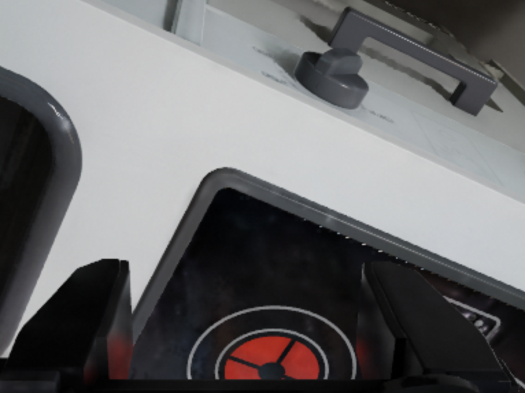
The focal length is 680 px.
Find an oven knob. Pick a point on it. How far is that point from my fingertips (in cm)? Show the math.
Where the fingertips would meet: pixel (242, 299), depth ≈ 16.4 cm
Oven knob: pixel (344, 88), depth ≈ 33.7 cm
Forward = object depth - fingertip depth = 33.7 - 16.4 = 17.3 cm
Right of the fingertips ≈ 5.6 cm
Down from the fingertips ≈ -8.2 cm
Straight-line distance = √(forward² + right² + down²) = √(17.3² + 5.6² + (-8.2)²) = 19.9 cm
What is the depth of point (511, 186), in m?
0.367
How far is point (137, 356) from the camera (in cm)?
36.3
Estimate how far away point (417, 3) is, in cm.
81.7
